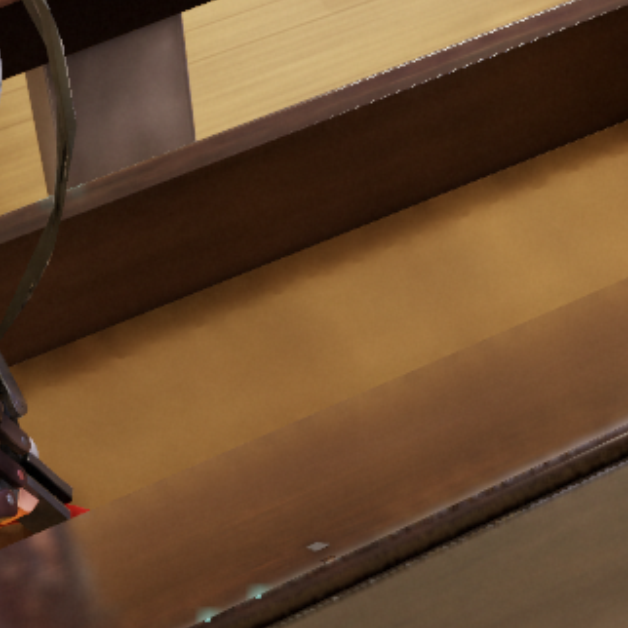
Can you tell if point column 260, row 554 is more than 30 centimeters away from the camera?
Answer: Yes
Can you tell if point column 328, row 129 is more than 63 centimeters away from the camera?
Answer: Yes
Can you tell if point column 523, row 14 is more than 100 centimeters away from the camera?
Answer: Yes
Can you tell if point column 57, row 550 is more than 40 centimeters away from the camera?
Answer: Yes
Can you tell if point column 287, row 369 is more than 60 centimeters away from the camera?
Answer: Yes
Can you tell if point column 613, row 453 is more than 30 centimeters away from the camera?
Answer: Yes
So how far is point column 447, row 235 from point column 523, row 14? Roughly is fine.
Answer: 128 centimeters
